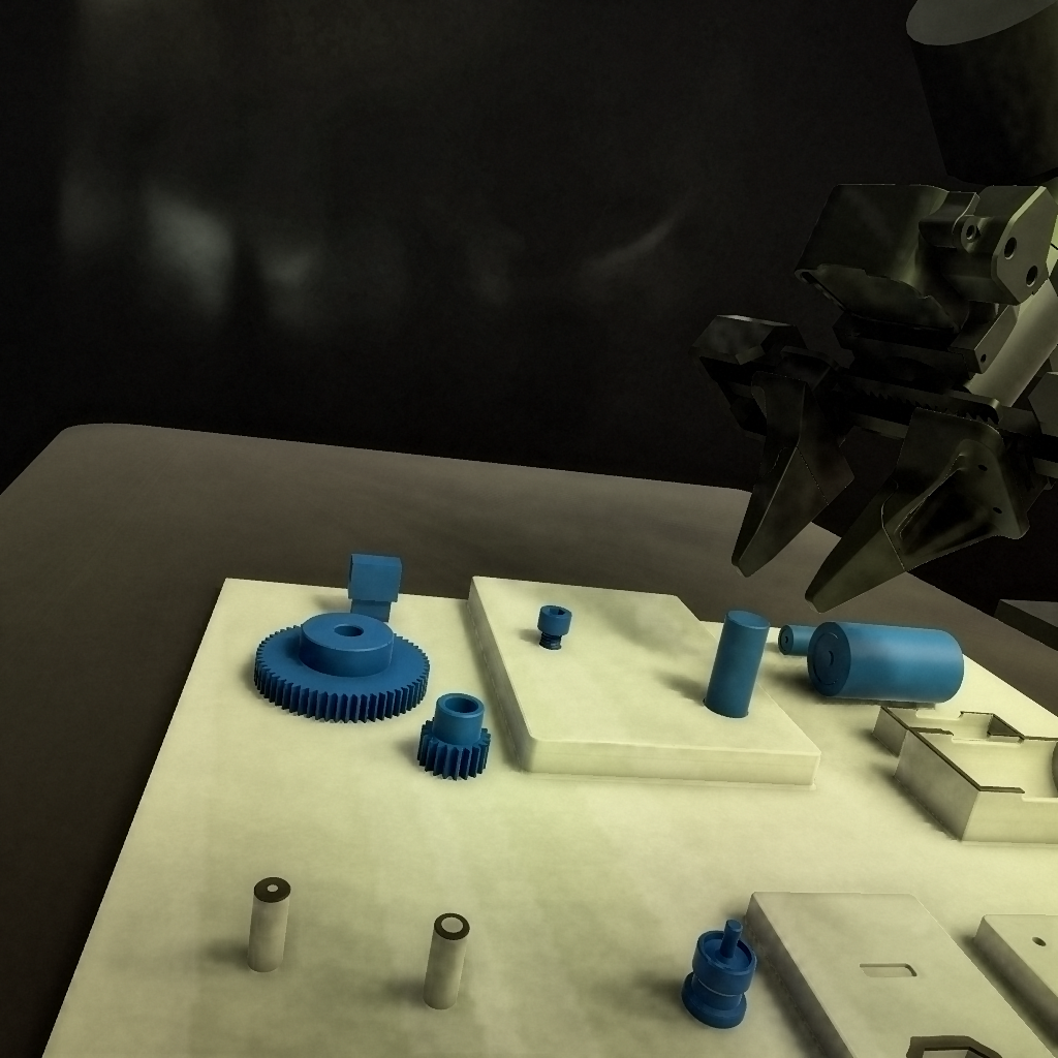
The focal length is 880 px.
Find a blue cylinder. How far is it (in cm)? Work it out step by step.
Position in the image: (725, 689)
Edge pixels: (724, 715), (749, 612)
Size in pixels = √((749 − 724)² + (715 − 612)²) = 106 px
Real size ≈ 3.9 cm
Distance from the camera = focal length × real size ÷ size in pixels = 880 × 3.9 ÷ 106 = 32.4 cm
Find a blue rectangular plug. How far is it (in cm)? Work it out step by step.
Position in the image: (371, 592)
Edge pixels: (348, 584), (398, 590)
Size in pixels = √((398 − 348)² + (590 − 584)²) = 50 px
Real size ≈ 2.2 cm
Distance from the camera = focal length × real size ÷ size in pixels = 880 × 2.2 ÷ 50 = 38.7 cm
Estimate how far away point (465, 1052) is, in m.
0.180
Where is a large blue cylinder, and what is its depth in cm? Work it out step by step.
Position in the image: (933, 668)
Edge pixels: (807, 657), (963, 668)
Size in pixels = √((963 − 807)² + (668 − 657)²) = 156 px
Real size ≈ 6.6 cm
Distance from the camera = focal length × real size ÷ size in pixels = 880 × 6.6 ÷ 156 = 37.2 cm
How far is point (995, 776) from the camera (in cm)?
32.8
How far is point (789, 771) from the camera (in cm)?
30.4
